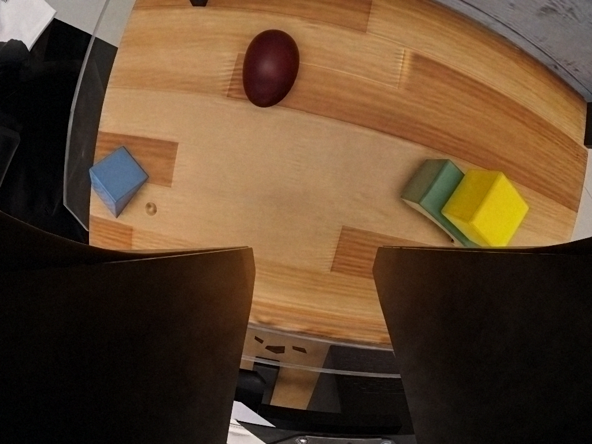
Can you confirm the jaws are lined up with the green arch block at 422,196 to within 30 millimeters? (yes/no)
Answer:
no
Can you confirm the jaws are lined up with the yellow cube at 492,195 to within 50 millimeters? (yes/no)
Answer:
no
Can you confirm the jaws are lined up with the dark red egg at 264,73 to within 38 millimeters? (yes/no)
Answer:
no
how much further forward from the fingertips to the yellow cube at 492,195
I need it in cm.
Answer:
That'd be 2.6 centimeters.
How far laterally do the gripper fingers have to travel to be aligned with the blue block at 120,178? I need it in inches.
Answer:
Roughly 4.5 inches to the left.
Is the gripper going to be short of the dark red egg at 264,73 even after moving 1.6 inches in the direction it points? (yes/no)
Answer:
yes
